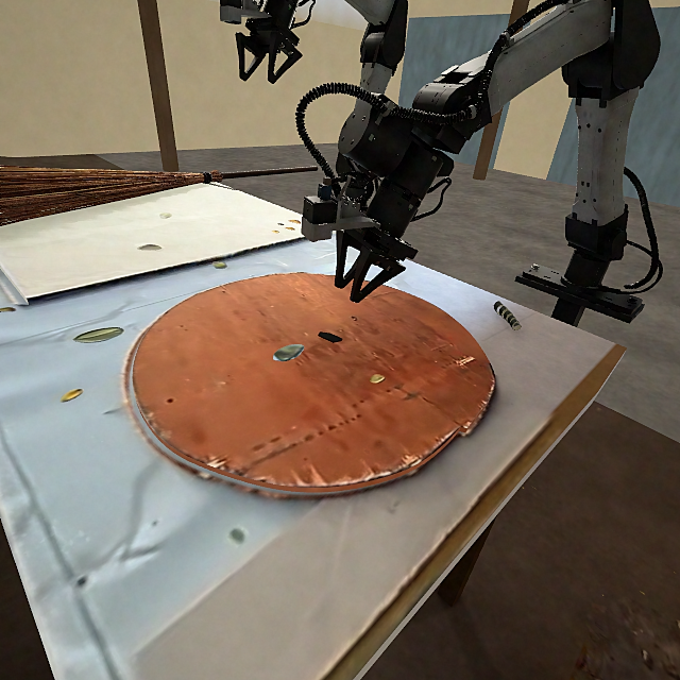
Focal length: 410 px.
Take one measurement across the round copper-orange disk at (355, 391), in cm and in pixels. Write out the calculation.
Actual size ≈ 43.3 cm
Endpoints: (137, 351), (480, 414)
Size in the image = √((480 - 137)² + (414 - 351)²) = 349 px
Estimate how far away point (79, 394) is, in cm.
46.0
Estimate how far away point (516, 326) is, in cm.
66.2
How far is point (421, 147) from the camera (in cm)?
47.7
